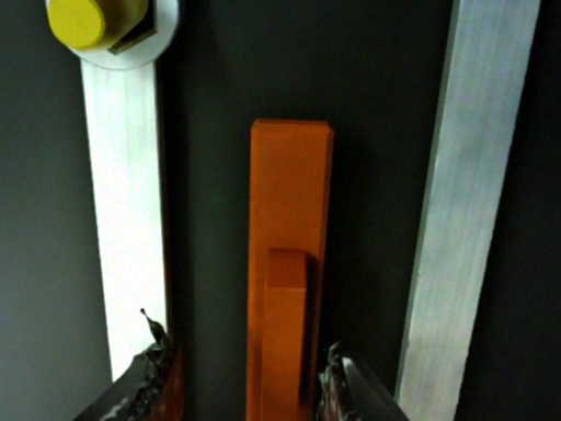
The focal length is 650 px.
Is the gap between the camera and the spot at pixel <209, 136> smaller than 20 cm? Yes
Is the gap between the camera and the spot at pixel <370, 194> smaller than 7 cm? No
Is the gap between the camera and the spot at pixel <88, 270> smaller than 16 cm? Yes
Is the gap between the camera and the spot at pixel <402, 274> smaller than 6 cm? No
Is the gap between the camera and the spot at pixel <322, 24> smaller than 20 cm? Yes
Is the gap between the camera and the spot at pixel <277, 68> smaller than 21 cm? Yes
